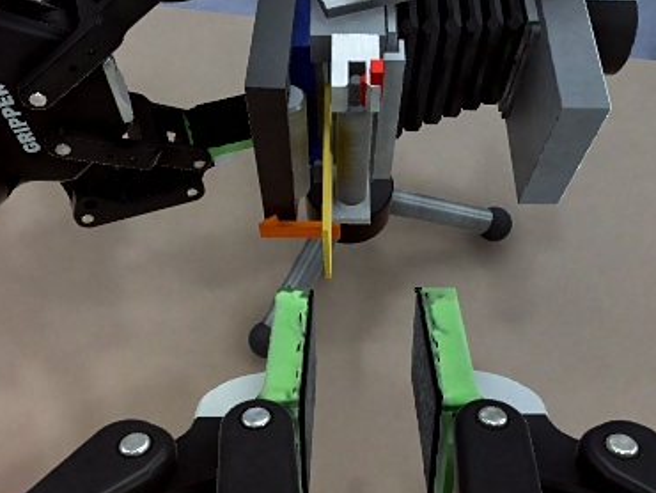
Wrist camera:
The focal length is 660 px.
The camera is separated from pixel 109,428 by 4.1 inches.
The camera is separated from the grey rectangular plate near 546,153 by 9.2 inches.
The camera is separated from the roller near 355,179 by 9.6 inches.
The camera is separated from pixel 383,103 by 9.5 inches.
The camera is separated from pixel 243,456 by 3.8 inches.
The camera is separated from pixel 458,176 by 16.6 inches.
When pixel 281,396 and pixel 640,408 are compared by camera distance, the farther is pixel 640,408.
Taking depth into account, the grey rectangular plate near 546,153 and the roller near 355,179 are 2.7 inches apart.
